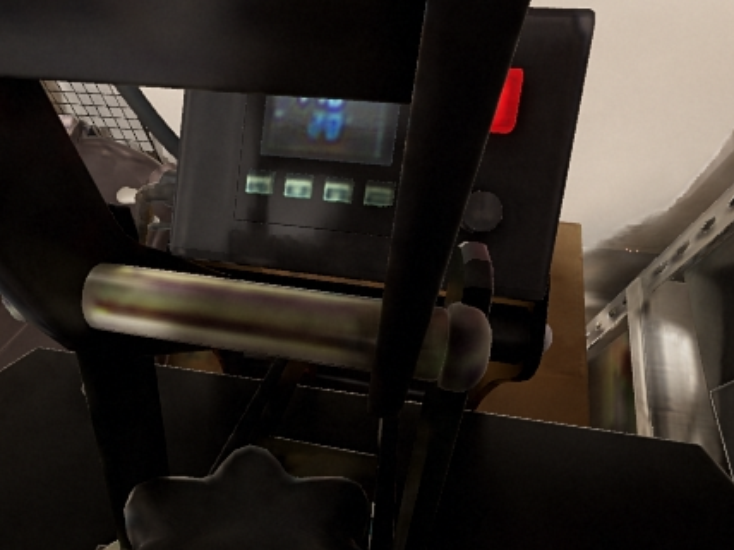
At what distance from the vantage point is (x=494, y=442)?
0.810 ft

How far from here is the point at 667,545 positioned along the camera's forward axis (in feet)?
0.645

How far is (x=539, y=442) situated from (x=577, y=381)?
0.216 metres

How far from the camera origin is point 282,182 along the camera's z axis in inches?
7.73

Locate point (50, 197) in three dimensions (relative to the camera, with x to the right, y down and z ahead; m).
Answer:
(-0.042, -0.010, 0.061)

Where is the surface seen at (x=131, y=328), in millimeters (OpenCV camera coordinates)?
(-37, 8, 71)

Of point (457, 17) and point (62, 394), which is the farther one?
point (62, 394)

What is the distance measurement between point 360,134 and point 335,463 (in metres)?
0.123

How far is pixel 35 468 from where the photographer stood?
0.184m

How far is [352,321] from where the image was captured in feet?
0.224

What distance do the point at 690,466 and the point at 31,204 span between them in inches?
11.45

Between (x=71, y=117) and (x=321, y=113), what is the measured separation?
0.392 meters

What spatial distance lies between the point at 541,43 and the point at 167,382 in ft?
0.770

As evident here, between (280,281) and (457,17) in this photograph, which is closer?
(457,17)

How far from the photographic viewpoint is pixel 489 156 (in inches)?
7.65

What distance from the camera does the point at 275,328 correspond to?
0.224 feet

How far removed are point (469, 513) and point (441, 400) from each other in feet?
0.478

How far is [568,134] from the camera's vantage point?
0.635 ft

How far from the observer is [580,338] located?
1.535 ft

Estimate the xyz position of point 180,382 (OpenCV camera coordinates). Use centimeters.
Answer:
(-10.7, 6.2, 26.4)

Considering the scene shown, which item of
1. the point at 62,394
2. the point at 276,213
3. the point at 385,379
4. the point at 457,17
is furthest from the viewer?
the point at 62,394

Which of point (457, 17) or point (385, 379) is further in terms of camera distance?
point (385, 379)

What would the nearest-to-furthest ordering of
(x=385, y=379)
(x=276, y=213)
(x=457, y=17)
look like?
1. (x=457, y=17)
2. (x=385, y=379)
3. (x=276, y=213)
